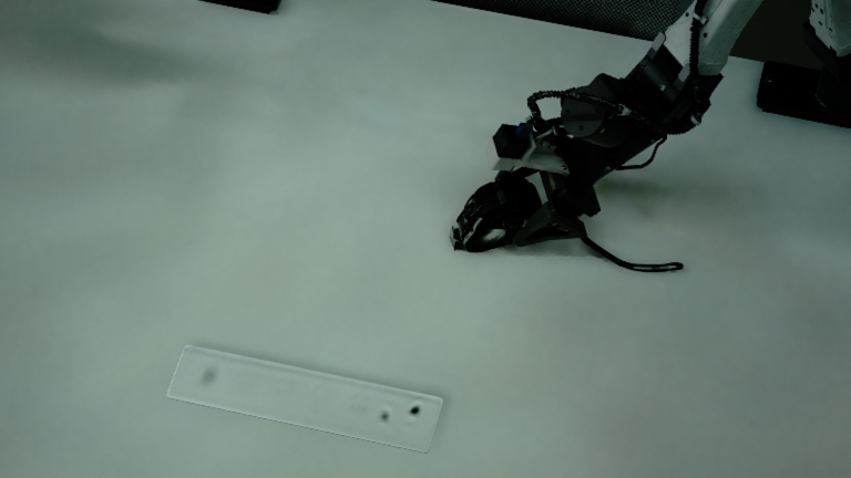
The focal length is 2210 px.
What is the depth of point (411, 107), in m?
2.666
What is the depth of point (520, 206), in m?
2.484
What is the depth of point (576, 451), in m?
2.380
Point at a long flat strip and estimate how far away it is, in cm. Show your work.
Pixel: (282, 383)
Edges: (176, 370), (436, 426)
Size in pixels = √((436 − 176)² + (426 − 370)²) = 266 px
Actual size ≈ 29.5 cm
Depth = focal length × actual size ÷ size in pixels = 2210 × 29.5 ÷ 266 = 245.1 cm
